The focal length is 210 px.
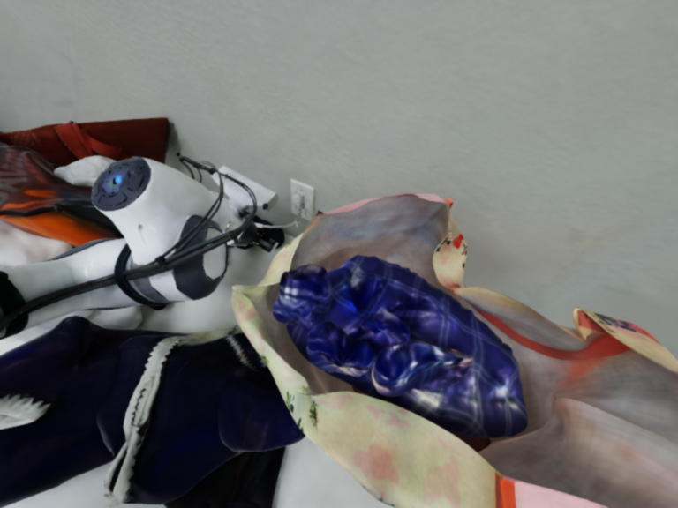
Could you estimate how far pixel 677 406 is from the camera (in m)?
0.196

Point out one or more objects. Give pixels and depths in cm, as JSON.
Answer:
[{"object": "wall socket", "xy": [306, 209], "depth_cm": 59.1}]

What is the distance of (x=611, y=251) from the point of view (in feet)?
1.201

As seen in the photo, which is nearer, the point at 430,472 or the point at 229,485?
the point at 430,472

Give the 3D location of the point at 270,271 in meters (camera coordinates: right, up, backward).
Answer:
(-0.086, -0.022, -0.260)

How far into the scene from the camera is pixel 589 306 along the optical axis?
0.450 m

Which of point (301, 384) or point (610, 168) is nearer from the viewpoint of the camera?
point (301, 384)

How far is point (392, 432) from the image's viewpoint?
19.6cm

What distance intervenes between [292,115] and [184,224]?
327 mm

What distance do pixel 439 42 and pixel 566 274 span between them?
0.491 metres

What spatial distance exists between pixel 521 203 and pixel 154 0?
792 millimetres

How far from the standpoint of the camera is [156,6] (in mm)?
400

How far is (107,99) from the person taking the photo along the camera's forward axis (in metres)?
0.633

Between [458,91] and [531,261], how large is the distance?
0.368m

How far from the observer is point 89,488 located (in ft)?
1.021

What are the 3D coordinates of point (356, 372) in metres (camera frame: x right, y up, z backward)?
(0.021, -0.147, -0.254)

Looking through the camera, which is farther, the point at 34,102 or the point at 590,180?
the point at 34,102

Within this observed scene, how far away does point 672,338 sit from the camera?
16.66 inches
